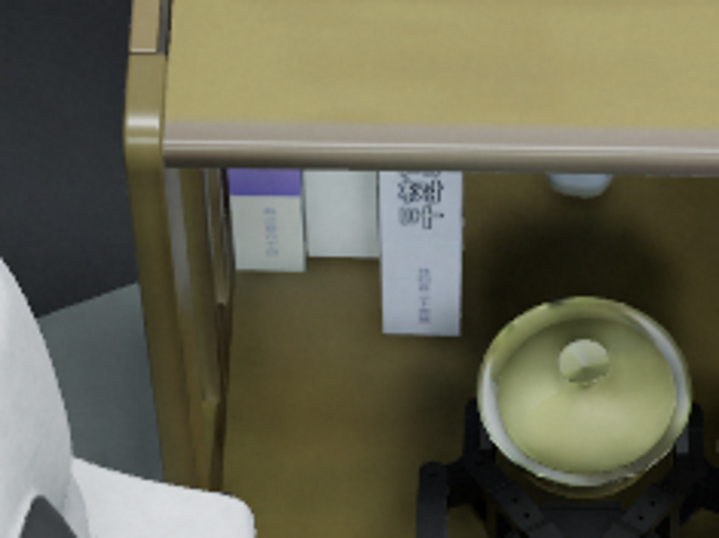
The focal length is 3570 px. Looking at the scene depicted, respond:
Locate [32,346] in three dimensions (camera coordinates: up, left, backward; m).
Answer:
(-0.020, 0.083, -0.906)

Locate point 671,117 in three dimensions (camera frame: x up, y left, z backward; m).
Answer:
(0.052, -0.107, -1.219)

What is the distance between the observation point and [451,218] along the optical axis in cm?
152.0

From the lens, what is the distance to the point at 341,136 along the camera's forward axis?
1217 mm

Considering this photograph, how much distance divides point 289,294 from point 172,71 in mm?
396

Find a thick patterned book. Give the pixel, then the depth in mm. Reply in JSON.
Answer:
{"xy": [405, 230], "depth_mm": 1530}

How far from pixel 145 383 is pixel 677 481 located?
0.965 meters

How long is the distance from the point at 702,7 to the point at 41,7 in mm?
1181

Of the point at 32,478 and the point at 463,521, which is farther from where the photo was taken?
the point at 463,521

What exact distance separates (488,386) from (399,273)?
95 mm

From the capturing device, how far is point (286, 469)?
1572 mm

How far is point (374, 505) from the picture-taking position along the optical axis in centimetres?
156.1

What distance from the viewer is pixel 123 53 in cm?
239.8

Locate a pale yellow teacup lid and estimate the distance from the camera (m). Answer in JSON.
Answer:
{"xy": [573, 411], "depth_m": 1.467}

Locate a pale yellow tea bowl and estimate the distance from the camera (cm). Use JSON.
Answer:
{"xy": [558, 310], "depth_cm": 150.4}

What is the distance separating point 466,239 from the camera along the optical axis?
1.632m

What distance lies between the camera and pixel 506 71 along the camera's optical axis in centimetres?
123.0

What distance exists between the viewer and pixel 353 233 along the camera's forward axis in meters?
1.610
